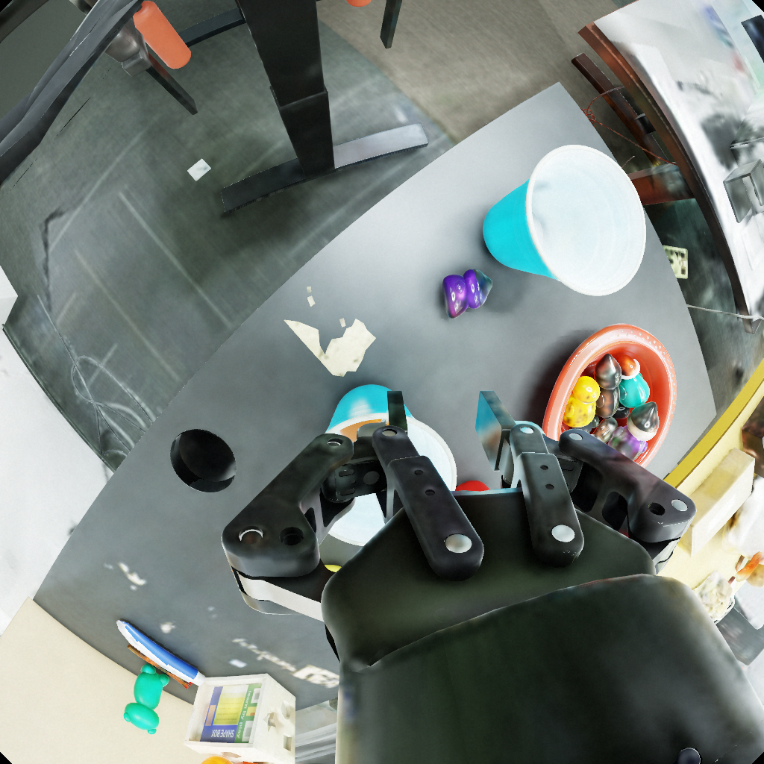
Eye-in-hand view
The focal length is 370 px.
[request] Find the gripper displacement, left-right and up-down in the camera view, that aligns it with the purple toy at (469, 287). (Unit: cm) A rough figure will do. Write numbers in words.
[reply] Five centimetres right, four centimetres up.
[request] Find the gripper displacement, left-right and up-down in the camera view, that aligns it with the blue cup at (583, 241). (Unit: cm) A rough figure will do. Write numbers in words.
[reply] Thirteen centimetres right, nine centimetres up.
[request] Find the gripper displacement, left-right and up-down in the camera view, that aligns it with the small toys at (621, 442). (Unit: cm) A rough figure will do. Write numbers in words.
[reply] Twenty-two centimetres right, ten centimetres down.
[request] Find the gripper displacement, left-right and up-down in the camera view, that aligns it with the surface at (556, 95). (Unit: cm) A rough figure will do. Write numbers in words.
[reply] Fifteen centimetres right, twenty-four centimetres up.
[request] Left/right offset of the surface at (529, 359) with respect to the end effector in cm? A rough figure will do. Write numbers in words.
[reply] Twelve centimetres right.
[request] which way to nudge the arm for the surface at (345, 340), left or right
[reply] Left.
